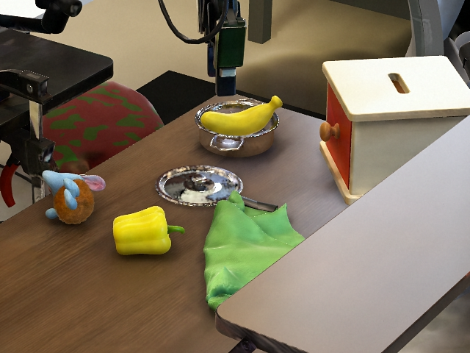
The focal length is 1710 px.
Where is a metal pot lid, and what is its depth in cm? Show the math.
Position in the image: (207, 184)
Opposite edges: (155, 185), (243, 185)
Span in the image = 243 - 155 = 88 px
Real span ~ 9.9 cm
Distance = focal length * real span / span in the image = 1710 * 9.9 / 88 = 192.4 cm
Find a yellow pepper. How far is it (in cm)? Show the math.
Position in the image: (132, 233)
Opposite edges: (115, 242), (172, 225)
Span in the image = sqrt((172 - 115)**2 + (242 - 225)**2) = 59 px
Real span ~ 6.3 cm
Distance = focal length * real span / span in the image = 1710 * 6.3 / 59 = 182.6 cm
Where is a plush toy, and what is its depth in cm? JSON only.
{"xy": [77, 188], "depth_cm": 182.0}
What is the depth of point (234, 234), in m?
1.799
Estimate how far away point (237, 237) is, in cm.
179.5
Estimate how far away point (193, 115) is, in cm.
209.5
